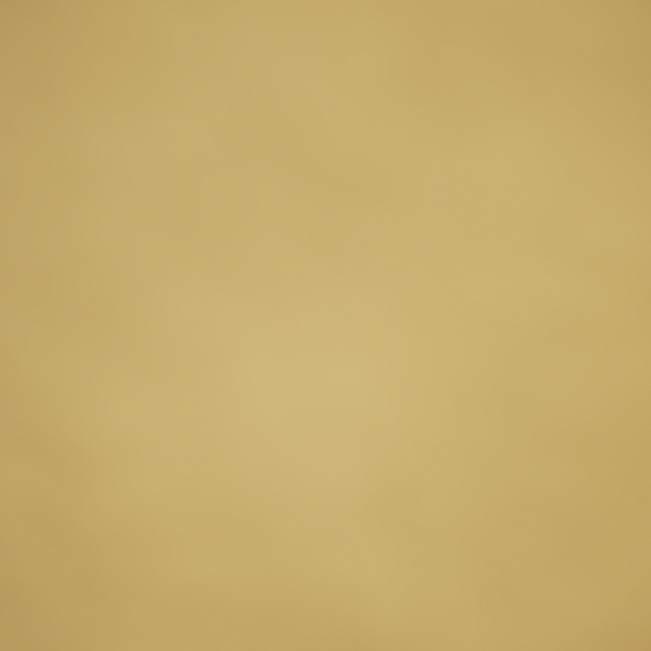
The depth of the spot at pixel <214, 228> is 42 cm.
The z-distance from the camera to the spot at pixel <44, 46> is 41 cm.
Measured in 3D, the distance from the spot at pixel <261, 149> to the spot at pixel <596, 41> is 6 cm.
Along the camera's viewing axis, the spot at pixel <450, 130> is 40 cm out.
